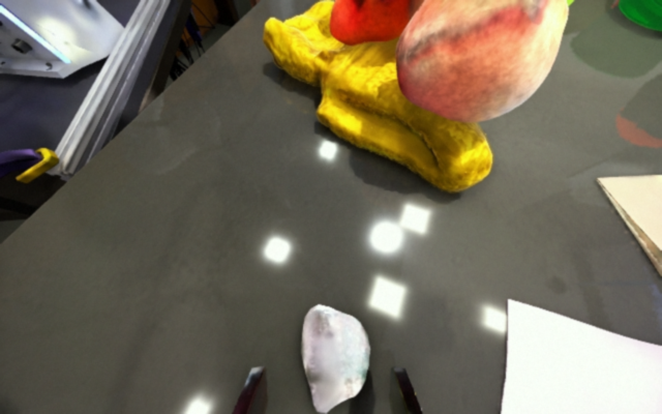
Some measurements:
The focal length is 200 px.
1. I'm checking: the whitish crumpled scrap seen at (330, 337) further than 0.07 metres from the camera? Format: JSON
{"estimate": true}
2. Report the depth value at the spot at pixel (594, 346). Use metres. Format: JSON
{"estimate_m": 0.128}
3. Does the spot at pixel (577, 335) or the spot at pixel (481, 16) sit farther from the camera? Format: JSON
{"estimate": "spot at pixel (577, 335)"}
